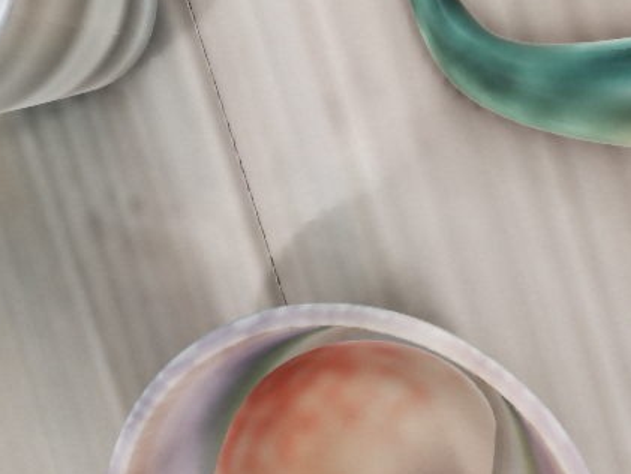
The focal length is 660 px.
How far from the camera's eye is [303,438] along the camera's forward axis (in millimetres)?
123

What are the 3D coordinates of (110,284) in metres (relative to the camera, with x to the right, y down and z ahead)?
(-0.060, 0.013, 0.199)

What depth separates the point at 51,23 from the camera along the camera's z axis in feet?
0.42

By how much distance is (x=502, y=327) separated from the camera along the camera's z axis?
169mm

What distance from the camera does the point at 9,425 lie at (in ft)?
0.71

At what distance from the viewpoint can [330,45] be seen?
171mm

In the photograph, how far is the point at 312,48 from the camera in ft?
0.57

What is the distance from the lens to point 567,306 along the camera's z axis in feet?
0.54

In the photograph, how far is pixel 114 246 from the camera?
197 millimetres

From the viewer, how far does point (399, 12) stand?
0.17m
